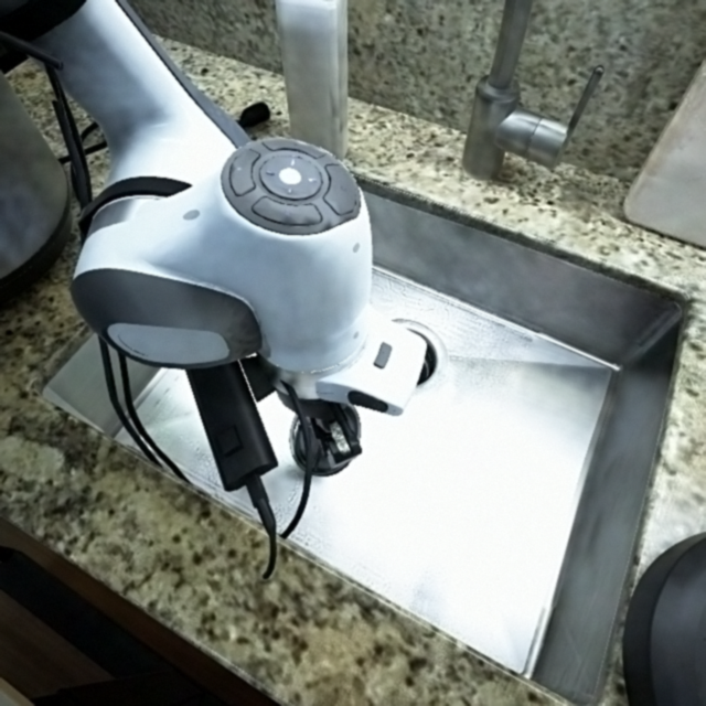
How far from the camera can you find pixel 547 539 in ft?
1.713

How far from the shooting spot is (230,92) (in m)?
0.665

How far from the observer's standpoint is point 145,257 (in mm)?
260

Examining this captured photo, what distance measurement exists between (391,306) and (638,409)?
0.320 m

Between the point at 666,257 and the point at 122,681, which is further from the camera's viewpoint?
the point at 122,681

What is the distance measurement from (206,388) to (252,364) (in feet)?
0.129

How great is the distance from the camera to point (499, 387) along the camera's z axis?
0.616 meters

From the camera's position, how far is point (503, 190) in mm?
570

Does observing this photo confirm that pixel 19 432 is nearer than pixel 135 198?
No

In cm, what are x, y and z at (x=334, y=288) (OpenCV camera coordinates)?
(-1.0, -3.5, 26.9)

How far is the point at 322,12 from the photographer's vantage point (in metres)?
0.447

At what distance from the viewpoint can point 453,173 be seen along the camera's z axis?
1.916 ft

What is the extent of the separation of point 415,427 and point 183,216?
40.7cm

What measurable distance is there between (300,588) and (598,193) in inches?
20.54

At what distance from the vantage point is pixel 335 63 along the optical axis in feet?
1.593

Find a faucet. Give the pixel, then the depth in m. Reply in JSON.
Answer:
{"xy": [516, 134], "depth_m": 0.508}

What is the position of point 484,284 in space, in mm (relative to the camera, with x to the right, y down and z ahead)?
(169, -88, 630)

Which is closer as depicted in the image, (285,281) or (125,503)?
(285,281)
